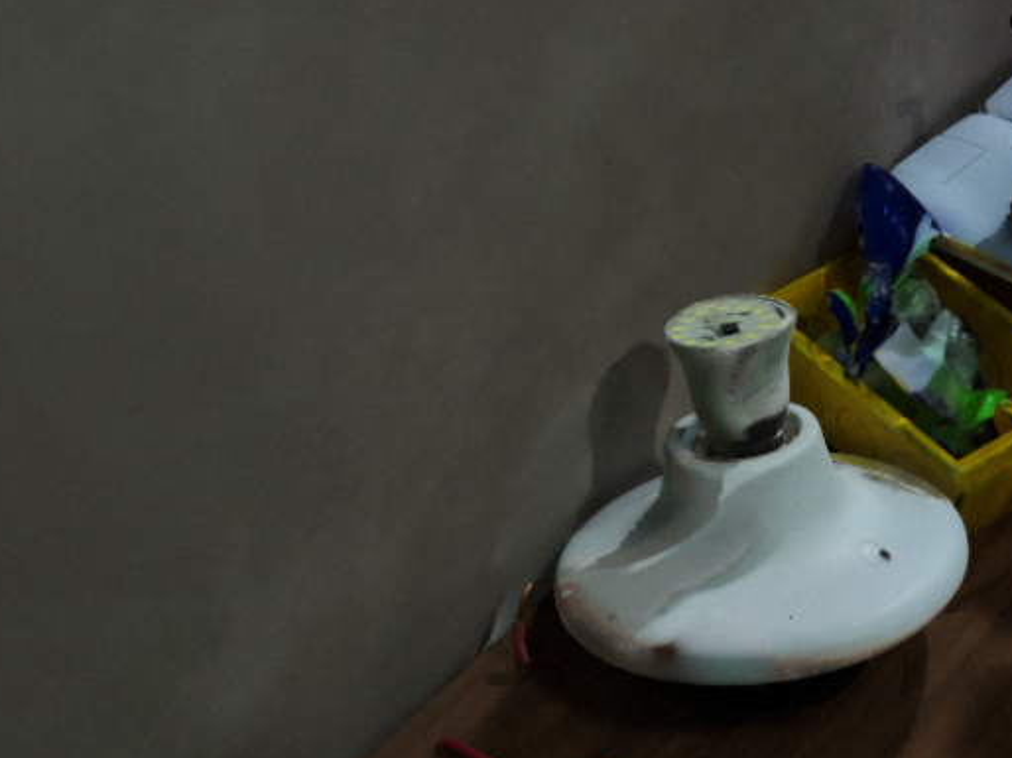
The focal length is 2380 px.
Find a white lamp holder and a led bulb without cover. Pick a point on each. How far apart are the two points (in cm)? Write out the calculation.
White lamp holder: pixel (660, 558), depth ≈ 76.4 cm
Led bulb without cover: pixel (743, 382), depth ≈ 75.1 cm
Difference across the image ≈ 6.3 cm
Depth difference = 76.4 - 75.1 = 1.3 cm
Total distance = sqrt(difference across the image^2 + depth difference^2) = sqrt(6.3^2 + 1.3^2) = 6.4 cm
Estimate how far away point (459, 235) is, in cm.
70.1
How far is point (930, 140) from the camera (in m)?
0.94
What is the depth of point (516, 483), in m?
0.78
